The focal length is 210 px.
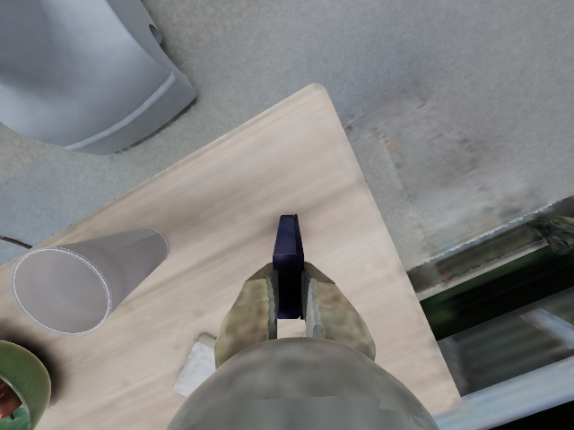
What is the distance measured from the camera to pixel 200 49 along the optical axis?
0.653 metres

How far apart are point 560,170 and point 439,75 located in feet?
1.811

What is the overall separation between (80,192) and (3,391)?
2.061 ft

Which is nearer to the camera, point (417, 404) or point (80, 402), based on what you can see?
point (417, 404)

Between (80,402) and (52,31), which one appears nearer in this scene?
(52,31)

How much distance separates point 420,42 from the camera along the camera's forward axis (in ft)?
2.108

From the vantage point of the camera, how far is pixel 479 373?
1.395 ft

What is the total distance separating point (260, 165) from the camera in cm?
28.9

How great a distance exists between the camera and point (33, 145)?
2.367ft

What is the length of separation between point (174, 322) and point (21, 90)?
52.2 cm

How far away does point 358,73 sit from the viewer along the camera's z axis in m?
0.663

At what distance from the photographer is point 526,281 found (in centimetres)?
69.9

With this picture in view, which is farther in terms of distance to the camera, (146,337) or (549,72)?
(549,72)

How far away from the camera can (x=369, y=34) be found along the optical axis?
2.097ft

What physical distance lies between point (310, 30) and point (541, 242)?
111.4 cm

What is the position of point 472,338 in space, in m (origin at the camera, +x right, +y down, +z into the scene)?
(0.434, 0.289, 0.486)

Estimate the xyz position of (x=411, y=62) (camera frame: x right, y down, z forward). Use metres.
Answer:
(0.391, -0.482, 0.654)
